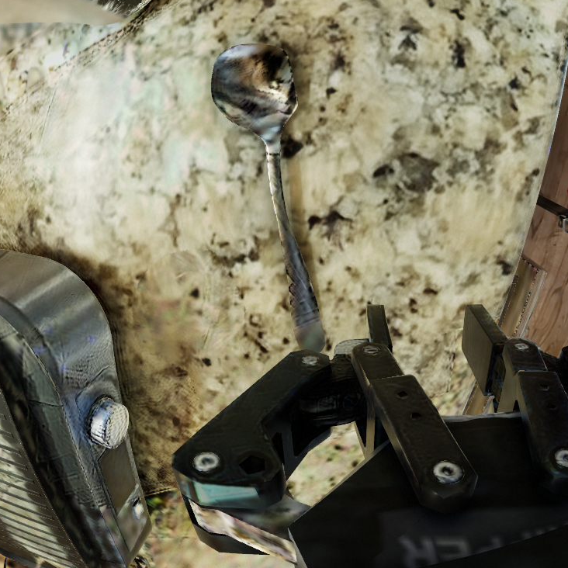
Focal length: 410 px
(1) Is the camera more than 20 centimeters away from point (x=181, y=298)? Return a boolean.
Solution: true
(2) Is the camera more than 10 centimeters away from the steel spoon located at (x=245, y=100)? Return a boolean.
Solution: true
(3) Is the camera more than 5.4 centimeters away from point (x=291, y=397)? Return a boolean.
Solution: true
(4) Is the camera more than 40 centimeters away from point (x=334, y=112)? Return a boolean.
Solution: false
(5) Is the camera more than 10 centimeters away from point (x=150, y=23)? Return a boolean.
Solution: true
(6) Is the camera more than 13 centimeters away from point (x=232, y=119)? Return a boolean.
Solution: true
